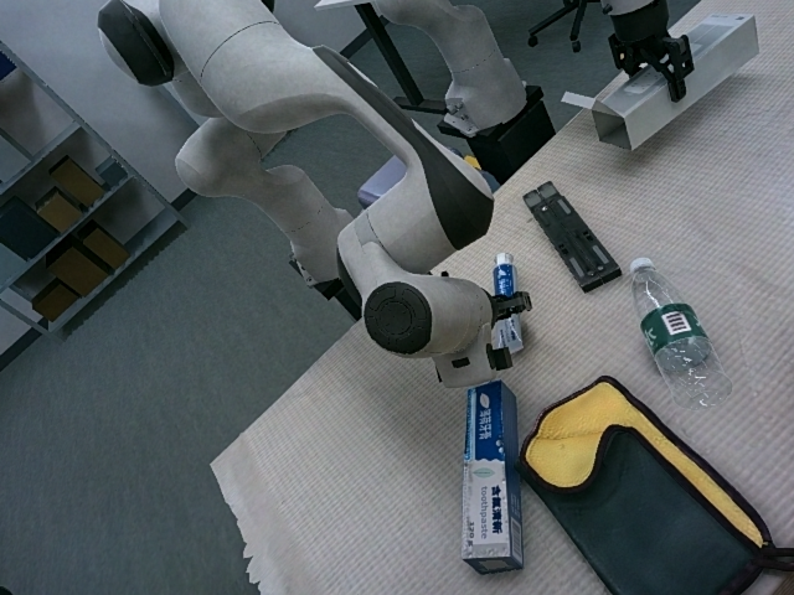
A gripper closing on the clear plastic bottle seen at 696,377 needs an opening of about 2.5 inches.
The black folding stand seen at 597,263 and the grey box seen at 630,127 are 8.9 inches apart.
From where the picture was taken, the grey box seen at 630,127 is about 33.4 inches away.
